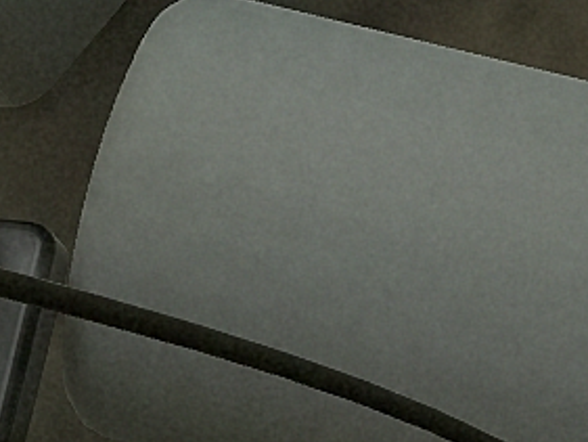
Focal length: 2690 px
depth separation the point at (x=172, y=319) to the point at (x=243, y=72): 3.9 inches
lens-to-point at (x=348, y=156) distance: 23.7 inches
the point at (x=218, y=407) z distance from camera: 24.2 inches
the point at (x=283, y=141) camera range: 23.8 inches
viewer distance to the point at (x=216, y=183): 23.7 inches
